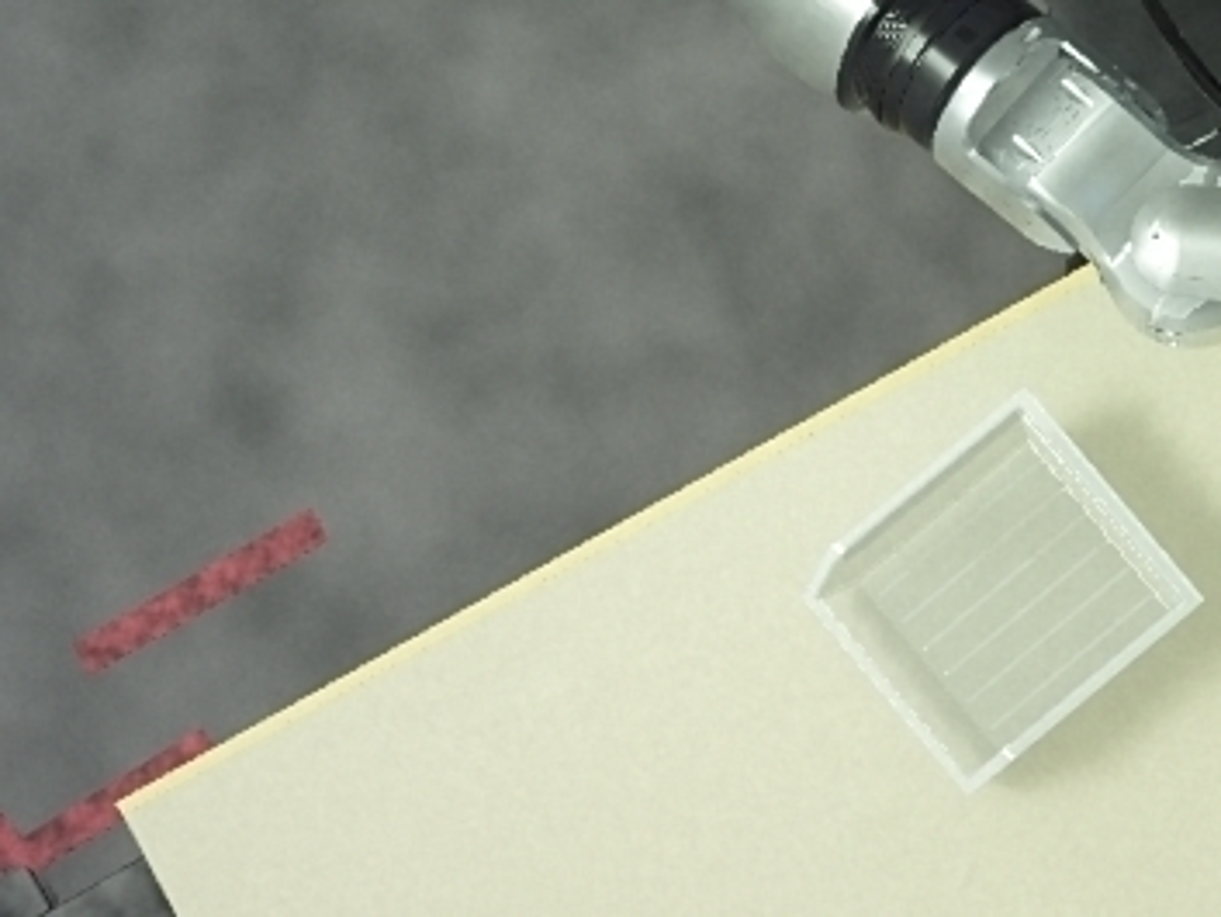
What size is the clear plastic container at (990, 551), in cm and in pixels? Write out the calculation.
Actual size ≈ 10.4 cm
Opposite edges: (878, 688), (1113, 493)
Size in pixels = √((1113 - 878)² + (688 - 493)²) = 305 px
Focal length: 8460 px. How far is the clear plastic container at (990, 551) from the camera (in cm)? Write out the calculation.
Depth = focal length · actual size / size in pixels = 8460 · 10.4 / 305 = 288.5 cm
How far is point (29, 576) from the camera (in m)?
3.640
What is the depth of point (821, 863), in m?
2.830
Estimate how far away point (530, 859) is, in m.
2.831
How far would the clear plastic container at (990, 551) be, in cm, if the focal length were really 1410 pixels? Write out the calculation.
Depth = focal length · actual size / size in pixels = 1410 · 10.4 / 305 = 48.1 cm
